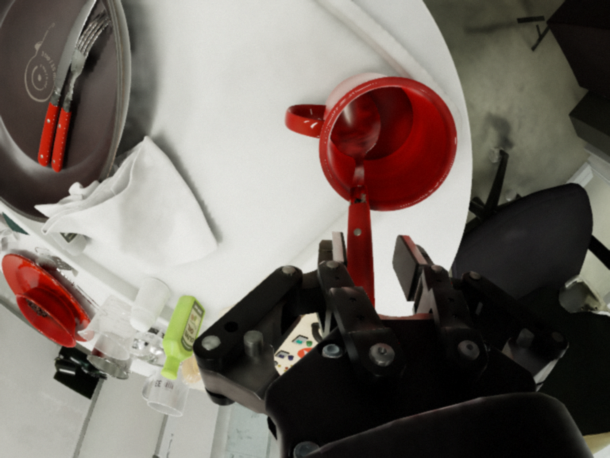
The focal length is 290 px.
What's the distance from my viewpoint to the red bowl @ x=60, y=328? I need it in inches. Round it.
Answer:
18
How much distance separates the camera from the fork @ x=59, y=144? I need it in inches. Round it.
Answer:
9
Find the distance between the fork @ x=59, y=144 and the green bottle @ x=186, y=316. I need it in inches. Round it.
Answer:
10
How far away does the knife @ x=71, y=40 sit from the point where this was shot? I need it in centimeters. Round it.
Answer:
17
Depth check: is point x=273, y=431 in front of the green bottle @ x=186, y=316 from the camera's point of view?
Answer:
yes
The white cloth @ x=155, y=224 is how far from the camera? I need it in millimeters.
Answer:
272
